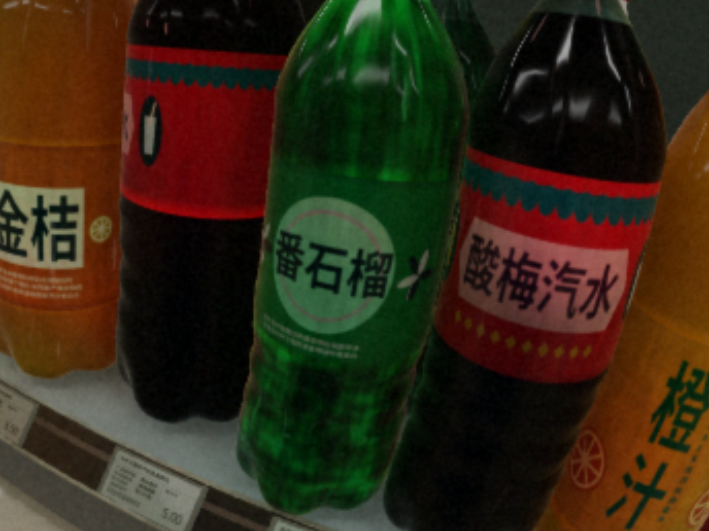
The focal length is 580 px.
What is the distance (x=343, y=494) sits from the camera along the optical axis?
0.953 ft

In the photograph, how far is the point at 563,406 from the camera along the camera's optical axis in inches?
9.19

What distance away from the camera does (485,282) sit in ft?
0.75

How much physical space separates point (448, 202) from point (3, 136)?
9.85 inches

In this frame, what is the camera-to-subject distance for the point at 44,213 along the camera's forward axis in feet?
0.99

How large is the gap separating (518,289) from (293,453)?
0.13m

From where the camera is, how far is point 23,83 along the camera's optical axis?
0.891 feet

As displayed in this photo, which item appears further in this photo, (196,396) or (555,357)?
(196,396)

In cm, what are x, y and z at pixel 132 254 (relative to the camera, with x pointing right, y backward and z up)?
(-12.3, -30.6, 0.4)

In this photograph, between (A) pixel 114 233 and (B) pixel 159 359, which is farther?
(A) pixel 114 233

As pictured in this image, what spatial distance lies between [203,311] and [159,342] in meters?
0.03

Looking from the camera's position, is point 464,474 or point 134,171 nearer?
point 464,474

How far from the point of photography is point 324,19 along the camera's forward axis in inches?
8.81

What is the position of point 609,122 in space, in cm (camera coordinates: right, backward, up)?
(9.4, -19.2, 4.5)

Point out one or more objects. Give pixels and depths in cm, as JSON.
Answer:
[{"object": "large green bottle", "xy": [314, 385], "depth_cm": 26.0}]

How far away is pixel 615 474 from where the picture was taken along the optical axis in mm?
242

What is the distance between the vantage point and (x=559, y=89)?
19.5 centimetres

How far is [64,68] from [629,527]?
0.38 m
